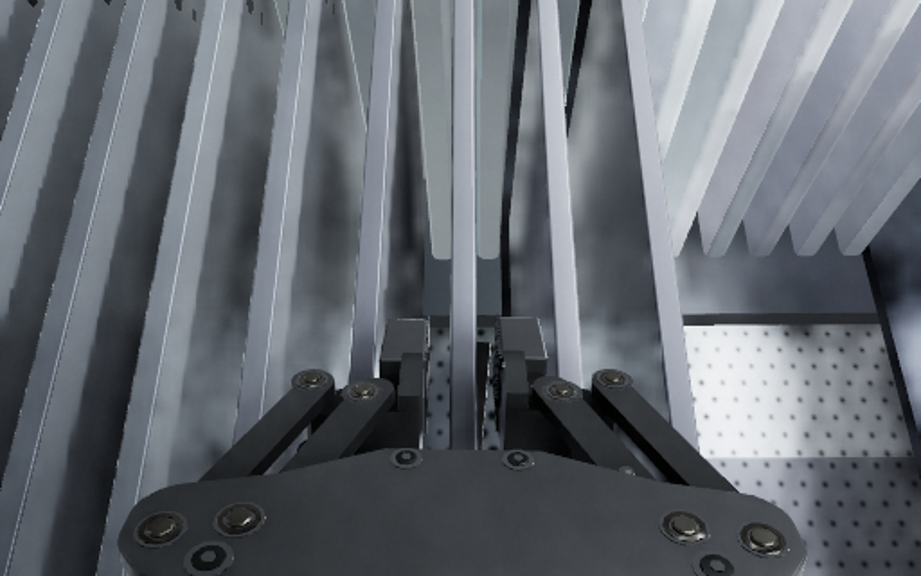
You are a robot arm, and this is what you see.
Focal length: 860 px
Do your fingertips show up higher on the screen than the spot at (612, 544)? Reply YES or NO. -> YES
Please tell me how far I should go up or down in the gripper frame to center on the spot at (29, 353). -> Down: 2.1 cm
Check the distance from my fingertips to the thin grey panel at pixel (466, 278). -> 1.7 cm
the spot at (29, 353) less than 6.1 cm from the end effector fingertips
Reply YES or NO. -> NO
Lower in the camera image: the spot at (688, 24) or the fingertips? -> The fingertips
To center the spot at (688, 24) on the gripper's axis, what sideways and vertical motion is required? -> Right: 7.7 cm, then up: 4.0 cm
